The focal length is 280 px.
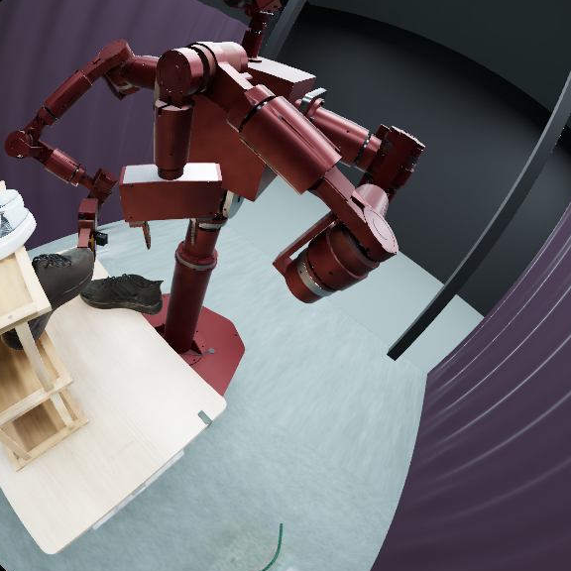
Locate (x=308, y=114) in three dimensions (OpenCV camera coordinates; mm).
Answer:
(43, -332, 474)

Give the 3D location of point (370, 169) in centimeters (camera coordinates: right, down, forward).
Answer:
(17.9, -24.7, 54.0)

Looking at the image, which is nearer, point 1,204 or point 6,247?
point 6,247

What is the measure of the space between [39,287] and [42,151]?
55.1 cm

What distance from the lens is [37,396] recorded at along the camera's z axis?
0.311m

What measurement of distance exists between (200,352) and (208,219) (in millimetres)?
847

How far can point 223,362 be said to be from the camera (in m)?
1.172

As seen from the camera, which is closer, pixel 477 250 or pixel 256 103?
pixel 256 103

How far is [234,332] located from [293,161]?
3.808 ft

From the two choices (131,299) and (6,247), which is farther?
(131,299)

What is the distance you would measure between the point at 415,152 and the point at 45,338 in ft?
2.663

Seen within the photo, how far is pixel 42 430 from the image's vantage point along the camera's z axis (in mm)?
390

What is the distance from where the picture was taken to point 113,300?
72.2cm

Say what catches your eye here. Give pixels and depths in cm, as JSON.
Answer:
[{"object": "dark sneaker", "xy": [148, 297], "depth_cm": 75.2}]

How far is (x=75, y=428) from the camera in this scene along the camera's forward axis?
43.8 cm

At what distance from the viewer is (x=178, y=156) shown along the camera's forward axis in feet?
0.980

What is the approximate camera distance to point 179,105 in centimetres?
24.4

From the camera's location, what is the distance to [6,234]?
0.265 metres
